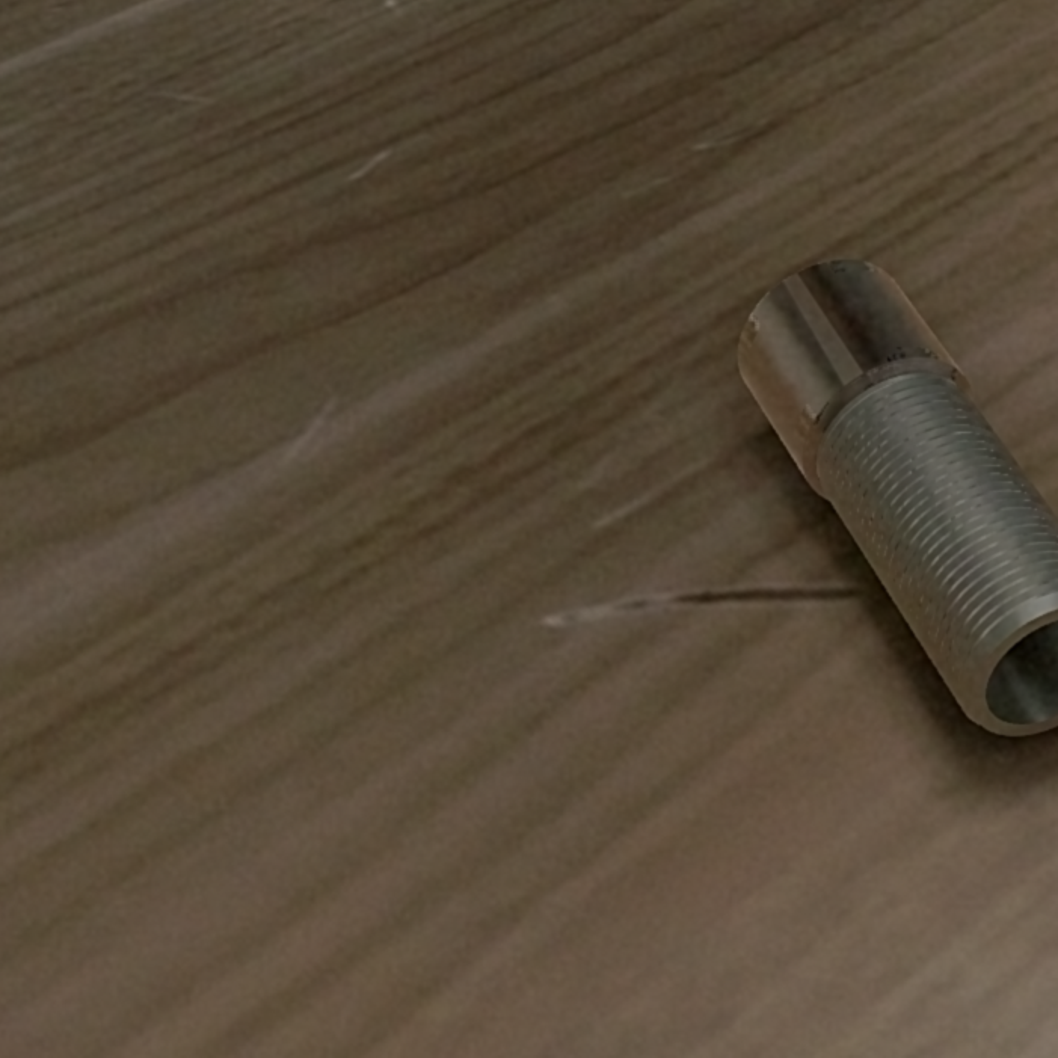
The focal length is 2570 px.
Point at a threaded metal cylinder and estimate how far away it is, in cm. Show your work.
Position in the image: (971, 545)
Edge pixels: (858, 546), (1005, 446)
Span in pixels = √((1005 - 858)² + (546 - 446)²) = 178 px
Real span ≈ 2.1 cm
Depth = focal length · real span / span in pixels = 2570 · 2.1 / 178 = 30.3 cm
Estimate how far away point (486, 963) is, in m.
0.266
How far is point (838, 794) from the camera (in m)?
0.283
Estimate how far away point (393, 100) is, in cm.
39.6
